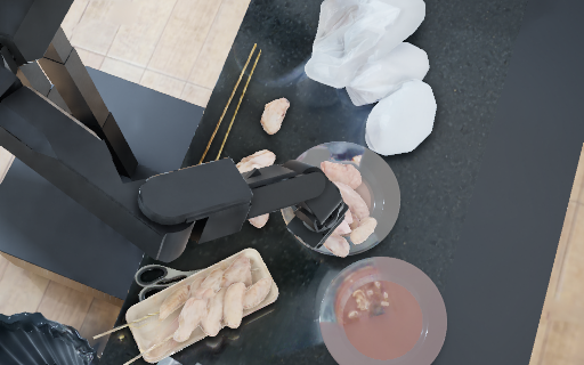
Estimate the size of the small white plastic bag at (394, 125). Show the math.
Actual size ≈ 18.1 cm
Edges: (371, 149), (432, 89)
Size in the image = sqrt((432 - 371)^2 + (149 - 89)^2) = 86 px
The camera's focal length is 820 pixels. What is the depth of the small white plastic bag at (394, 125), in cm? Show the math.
Depth = focal length * actual size / size in the image = 820 * 18.1 / 86 = 172.6 cm
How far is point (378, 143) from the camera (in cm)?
161.4
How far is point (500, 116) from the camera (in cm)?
166.7
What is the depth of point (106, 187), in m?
1.170
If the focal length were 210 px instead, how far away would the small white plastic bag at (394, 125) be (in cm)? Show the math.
Depth = focal length * actual size / size in the image = 210 * 18.1 / 86 = 44.2 cm
